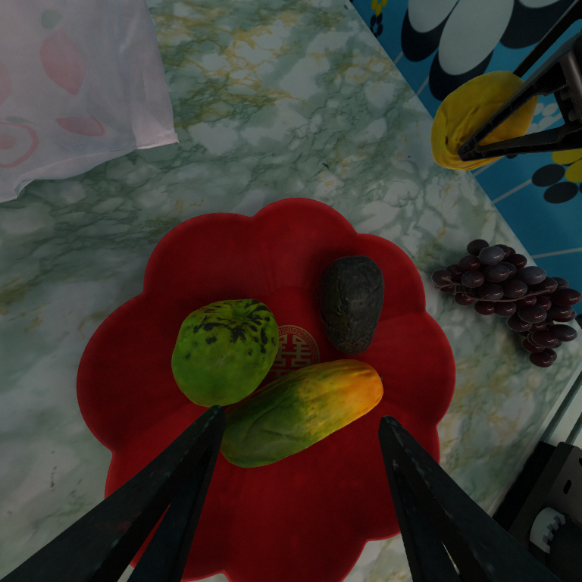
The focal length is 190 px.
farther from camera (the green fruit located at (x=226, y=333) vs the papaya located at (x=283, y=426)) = The papaya
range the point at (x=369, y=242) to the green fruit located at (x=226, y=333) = 13.9 cm
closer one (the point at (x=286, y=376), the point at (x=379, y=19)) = The point at (x=286, y=376)
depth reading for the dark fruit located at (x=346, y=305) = 14.2 cm
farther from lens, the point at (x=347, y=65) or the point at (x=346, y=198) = The point at (x=347, y=65)
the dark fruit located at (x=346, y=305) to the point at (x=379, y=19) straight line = 51.4 cm
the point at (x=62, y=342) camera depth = 14.8 cm
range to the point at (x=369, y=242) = 17.0 cm
